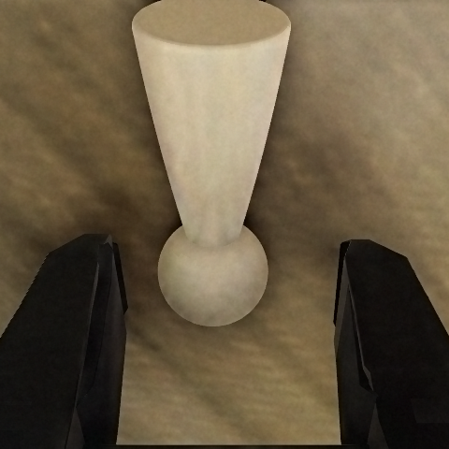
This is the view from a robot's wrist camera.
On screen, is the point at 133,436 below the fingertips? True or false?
True.
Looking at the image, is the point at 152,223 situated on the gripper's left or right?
Left.
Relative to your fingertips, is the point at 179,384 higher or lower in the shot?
Lower.
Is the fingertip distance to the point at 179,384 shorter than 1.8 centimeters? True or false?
False.
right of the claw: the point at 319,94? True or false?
True.
